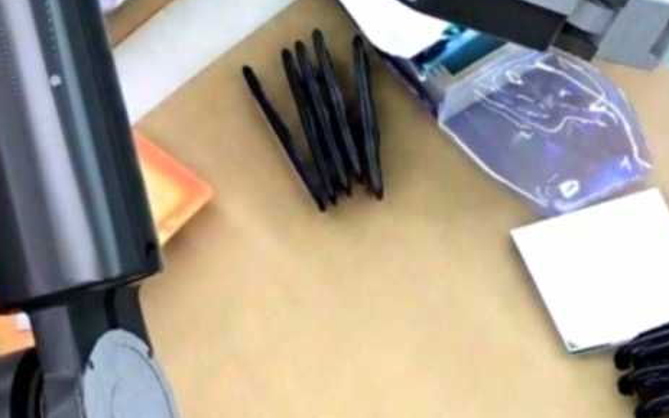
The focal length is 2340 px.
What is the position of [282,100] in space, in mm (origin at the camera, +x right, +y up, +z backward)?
(-29, 61, -1311)

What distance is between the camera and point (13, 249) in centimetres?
85.1

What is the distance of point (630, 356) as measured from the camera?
3.926 feet

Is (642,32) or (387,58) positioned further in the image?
(387,58)

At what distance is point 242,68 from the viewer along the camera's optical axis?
1.298m

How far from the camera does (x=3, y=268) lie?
85.5cm

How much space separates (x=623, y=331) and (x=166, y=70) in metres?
0.311

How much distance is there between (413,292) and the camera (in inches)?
49.02

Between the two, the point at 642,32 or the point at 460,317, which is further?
the point at 460,317

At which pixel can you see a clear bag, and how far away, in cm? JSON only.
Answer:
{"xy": [597, 148], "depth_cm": 123.5}

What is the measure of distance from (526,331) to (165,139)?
9.36 inches

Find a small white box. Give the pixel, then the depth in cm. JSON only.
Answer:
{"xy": [578, 262], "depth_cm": 123.0}

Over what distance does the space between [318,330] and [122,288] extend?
37.1cm

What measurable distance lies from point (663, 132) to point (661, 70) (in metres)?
0.039

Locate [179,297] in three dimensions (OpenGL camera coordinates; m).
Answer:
(-0.083, -0.047, -1.268)

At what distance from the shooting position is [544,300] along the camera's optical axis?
1224mm

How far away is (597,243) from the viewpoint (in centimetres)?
123.3

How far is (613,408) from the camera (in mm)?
1197
